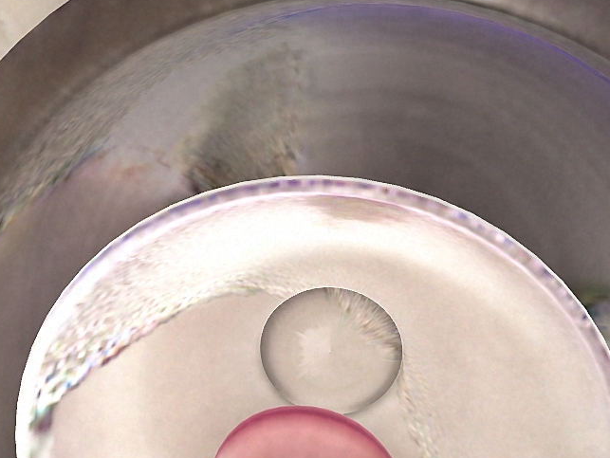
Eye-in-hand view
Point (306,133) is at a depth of 0.224 meters.
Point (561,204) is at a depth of 0.218 meters.
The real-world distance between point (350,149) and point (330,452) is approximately 0.093 meters.
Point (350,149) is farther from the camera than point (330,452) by 0.062 meters.
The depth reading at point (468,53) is 0.199 meters.
